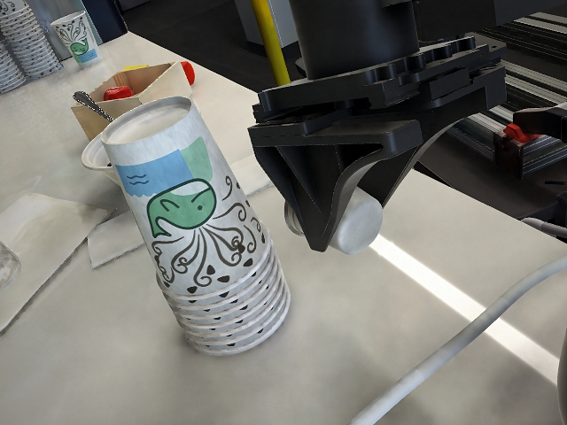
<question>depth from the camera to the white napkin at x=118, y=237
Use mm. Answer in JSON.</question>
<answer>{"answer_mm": 520}</answer>
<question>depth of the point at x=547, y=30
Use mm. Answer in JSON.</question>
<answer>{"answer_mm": 641}</answer>
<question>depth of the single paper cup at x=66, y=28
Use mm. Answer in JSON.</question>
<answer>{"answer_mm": 1147}</answer>
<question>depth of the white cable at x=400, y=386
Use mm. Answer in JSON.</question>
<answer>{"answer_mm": 224}</answer>
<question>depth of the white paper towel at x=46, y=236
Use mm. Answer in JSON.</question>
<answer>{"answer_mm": 564}</answer>
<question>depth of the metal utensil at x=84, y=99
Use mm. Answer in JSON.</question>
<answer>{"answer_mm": 672}</answer>
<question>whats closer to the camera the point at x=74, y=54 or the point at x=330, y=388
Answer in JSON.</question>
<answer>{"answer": "point at x=330, y=388"}</answer>
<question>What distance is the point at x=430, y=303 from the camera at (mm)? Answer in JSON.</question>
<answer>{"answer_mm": 340}</answer>
